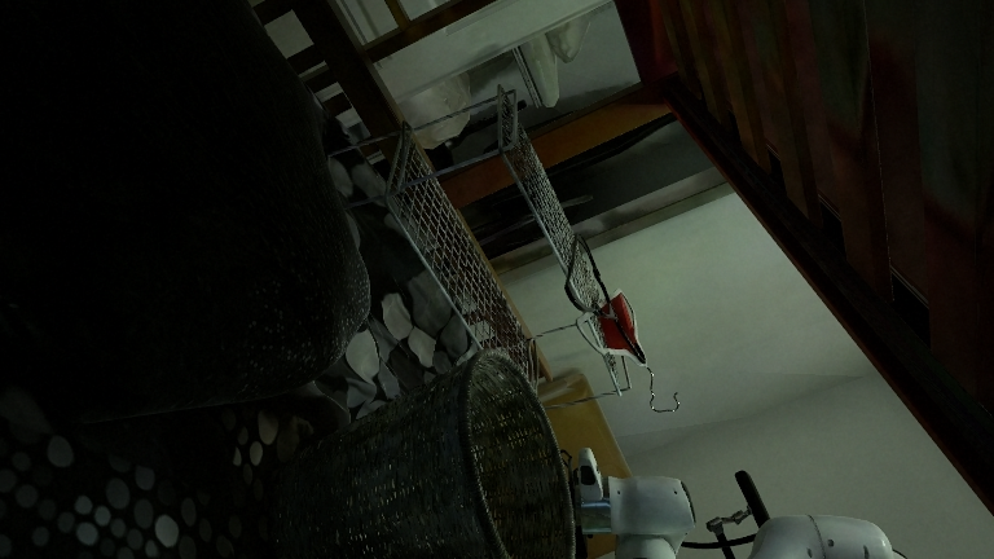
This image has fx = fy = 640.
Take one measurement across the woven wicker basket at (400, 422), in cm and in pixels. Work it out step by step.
True size: about 32.8 cm
Edges: (297, 453), (560, 453)
Size in the image = 560 - 297 = 263 px
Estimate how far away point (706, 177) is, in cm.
236.3
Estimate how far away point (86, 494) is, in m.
0.479
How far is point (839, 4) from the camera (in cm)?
49.6
